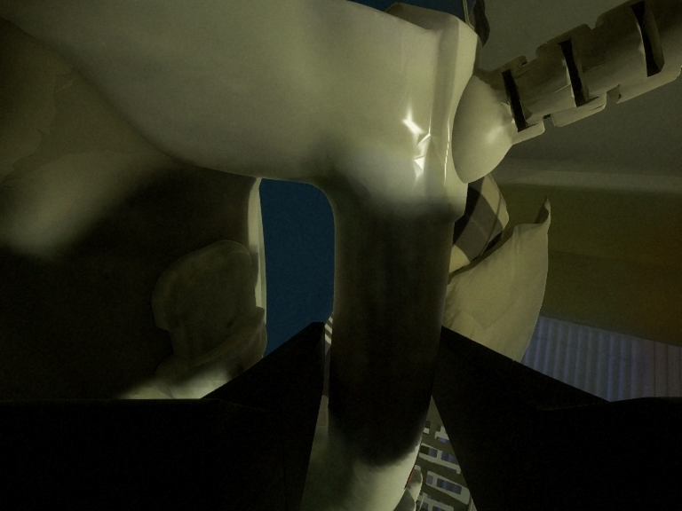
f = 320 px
Question: Guess how far the iron power cord at pixel x=572, y=67 is from the lens. Answer in inches.
Answer: About 1.9 inches.

Question: camera to the surface at x=250, y=207 distance pls
Answer in inches.
Answer: The surface at x=250, y=207 sits about 5.1 inches away.

Question: Does the gap between the lens and the surface at x=67, y=460 exceed 3 inches?
Answer: No.

Question: What's nearer the camera in this picture, the surface at x=194, y=211 or the surface at x=528, y=339?
Answer: The surface at x=194, y=211 is nearer.

Question: Give the depth of the surface at x=463, y=444 relative to the camera. Answer in inches.
Answer: Close to 3.0 inches.

Question: What's the distance from my viewpoint to the surface at x=352, y=382, in inches?
Answer: Close to 2.9 inches.

Question: Measure the iron power cord at pixel x=572, y=67 to the surface at x=194, y=211, straight line. Answer in inches.
Answer: Looks like 3.6 inches.

